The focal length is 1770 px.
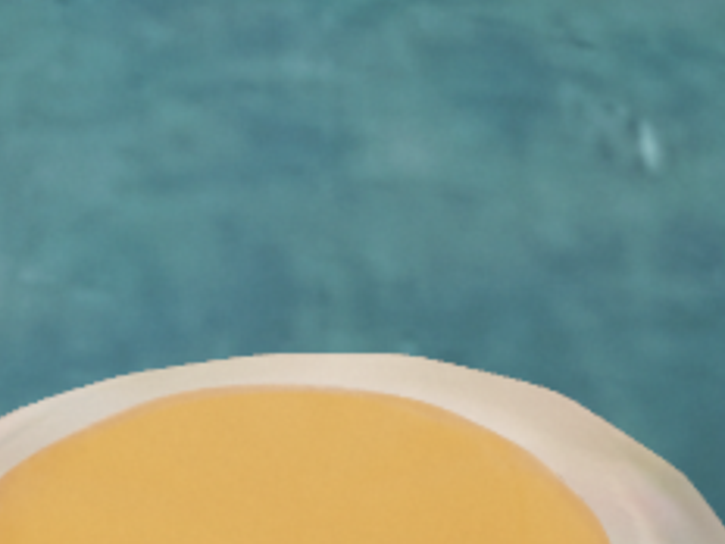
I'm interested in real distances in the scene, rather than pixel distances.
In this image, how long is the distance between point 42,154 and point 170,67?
0.109 feet

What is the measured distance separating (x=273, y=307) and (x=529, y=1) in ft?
0.313

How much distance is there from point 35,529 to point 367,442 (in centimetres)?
3.5

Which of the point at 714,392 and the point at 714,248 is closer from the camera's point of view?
the point at 714,392

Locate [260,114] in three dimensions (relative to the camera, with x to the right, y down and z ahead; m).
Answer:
(-0.020, -0.031, 0.346)

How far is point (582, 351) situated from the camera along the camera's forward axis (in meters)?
0.312

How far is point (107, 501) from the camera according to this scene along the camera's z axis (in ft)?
0.553

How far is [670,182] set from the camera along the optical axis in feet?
1.107

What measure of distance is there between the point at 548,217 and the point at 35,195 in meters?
0.096

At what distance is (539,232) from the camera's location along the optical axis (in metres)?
0.329

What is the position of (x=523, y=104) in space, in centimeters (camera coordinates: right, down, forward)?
(3.2, -3.3, 34.9)

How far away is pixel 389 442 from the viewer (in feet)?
0.586

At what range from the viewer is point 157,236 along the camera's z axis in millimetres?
326

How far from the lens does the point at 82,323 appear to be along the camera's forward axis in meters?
0.313

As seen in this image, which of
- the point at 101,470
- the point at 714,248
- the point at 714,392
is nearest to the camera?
the point at 101,470

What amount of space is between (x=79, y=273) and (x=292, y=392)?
5.52 inches

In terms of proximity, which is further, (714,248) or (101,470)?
(714,248)

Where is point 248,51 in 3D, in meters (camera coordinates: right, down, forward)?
(-0.023, -0.045, 0.357)

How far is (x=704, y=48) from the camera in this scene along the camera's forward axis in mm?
360

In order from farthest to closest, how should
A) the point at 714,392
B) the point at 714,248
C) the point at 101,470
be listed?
the point at 714,248, the point at 714,392, the point at 101,470

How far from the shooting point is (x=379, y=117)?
34.6 centimetres
